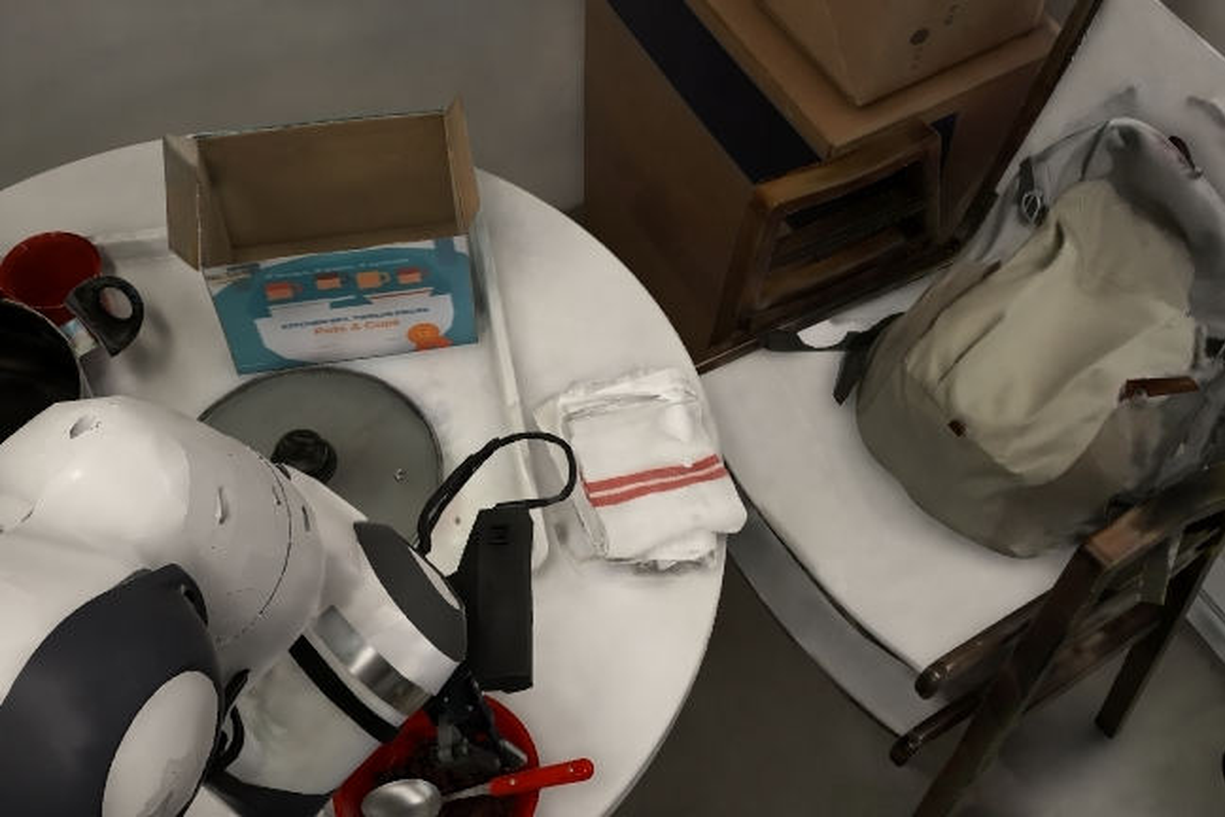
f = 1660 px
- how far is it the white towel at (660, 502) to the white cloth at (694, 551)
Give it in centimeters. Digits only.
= 6
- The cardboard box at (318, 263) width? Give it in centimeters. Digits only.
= 26
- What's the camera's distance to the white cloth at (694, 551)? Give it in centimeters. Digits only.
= 148
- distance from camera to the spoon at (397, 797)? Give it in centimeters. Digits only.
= 135
